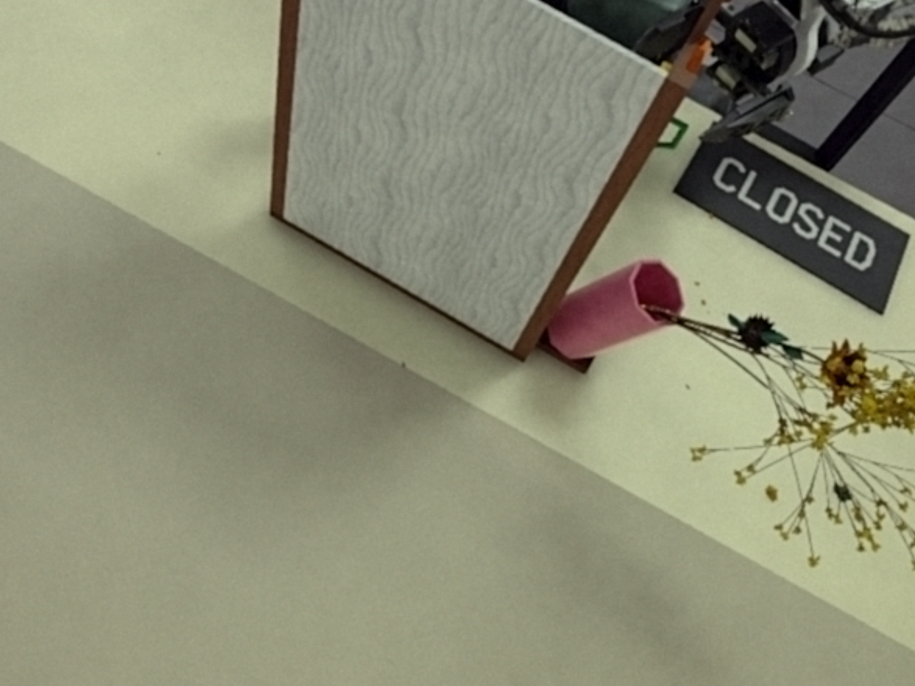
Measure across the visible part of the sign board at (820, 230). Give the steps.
True size ≈ 20.4 cm
Opposite edges: (692, 156), (897, 275)
Size in the image = √((897 - 692)² + (275 - 156)²) = 237 px
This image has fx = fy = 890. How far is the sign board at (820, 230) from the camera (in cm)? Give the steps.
Distance from the camera = focal length × true size / size in the image = 890 × 20.4 / 237 = 76.6 cm
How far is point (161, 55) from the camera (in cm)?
71.2
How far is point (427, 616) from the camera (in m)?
0.547
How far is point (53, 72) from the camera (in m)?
0.681
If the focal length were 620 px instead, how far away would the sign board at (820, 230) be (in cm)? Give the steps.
Distance from the camera = focal length × true size / size in the image = 620 × 20.4 / 237 = 53.4 cm
